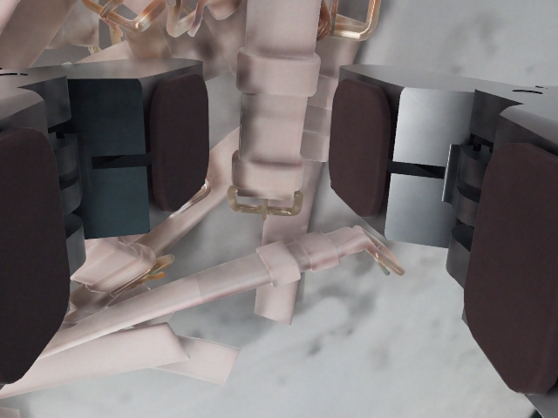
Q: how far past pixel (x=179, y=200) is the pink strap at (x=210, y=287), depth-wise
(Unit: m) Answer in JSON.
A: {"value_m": 0.071}
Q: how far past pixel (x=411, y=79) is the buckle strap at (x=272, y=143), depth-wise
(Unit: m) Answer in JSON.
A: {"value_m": 0.051}
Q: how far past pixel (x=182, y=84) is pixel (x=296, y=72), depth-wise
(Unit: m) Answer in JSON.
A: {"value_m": 0.032}
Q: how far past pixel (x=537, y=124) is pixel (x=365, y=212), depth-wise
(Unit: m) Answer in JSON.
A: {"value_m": 0.051}
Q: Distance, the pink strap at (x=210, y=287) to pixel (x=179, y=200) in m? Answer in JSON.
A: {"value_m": 0.077}
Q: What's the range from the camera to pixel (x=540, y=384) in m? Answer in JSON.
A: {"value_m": 0.061}
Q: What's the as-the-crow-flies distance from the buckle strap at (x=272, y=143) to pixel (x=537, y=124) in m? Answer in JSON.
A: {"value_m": 0.106}
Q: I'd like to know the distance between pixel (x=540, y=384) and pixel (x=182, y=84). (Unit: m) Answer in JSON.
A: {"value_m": 0.090}
